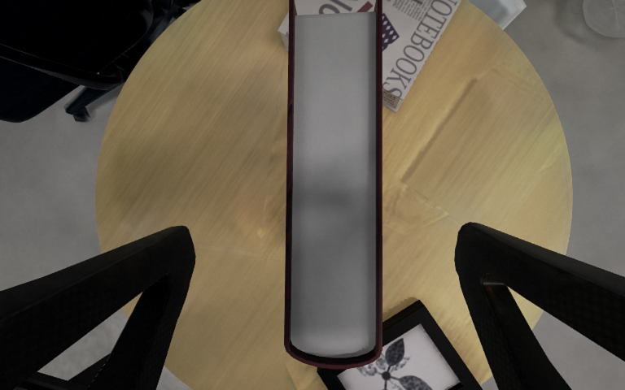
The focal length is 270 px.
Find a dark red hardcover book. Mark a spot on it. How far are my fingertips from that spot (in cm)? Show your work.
Where the fingertips would meet: at (324, 239), depth ≈ 8.3 cm
Dark red hardcover book: at (315, 302), depth ≈ 11.8 cm
Ahead = object depth − fingertip depth = 11.8 − 8.3 = 3.5 cm
Right of the fingertips ≈ -0.3 cm
Down from the fingertips ≈ 3.4 cm
Distance = √(ahead² + right² + down²) = √(3.5² + (-0.3)² + 3.4²) = 4.9 cm
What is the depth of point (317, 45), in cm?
12.3
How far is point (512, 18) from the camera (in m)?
0.682
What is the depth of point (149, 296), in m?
0.069
